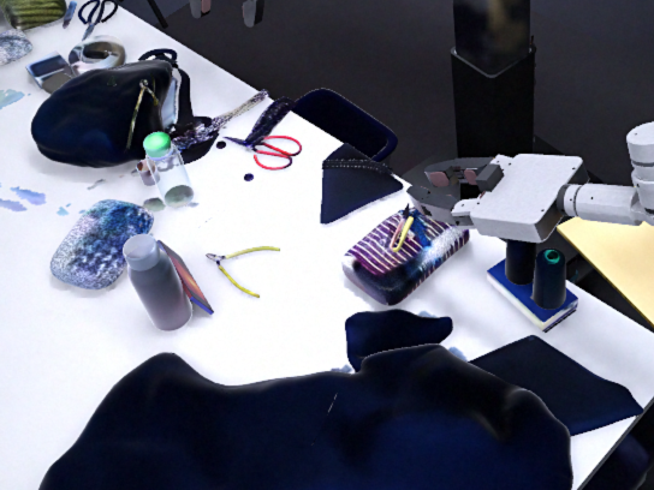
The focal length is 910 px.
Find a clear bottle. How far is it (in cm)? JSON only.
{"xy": [168, 172], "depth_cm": 177.2}
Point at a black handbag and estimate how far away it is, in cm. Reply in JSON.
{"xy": [78, 127], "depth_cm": 185.7}
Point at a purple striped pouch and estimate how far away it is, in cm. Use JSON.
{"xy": [446, 239], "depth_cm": 164.3}
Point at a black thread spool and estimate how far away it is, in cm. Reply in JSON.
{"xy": [552, 285], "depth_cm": 149.9}
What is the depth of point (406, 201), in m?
1.798
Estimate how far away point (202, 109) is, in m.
2.047
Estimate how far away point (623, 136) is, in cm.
290.6
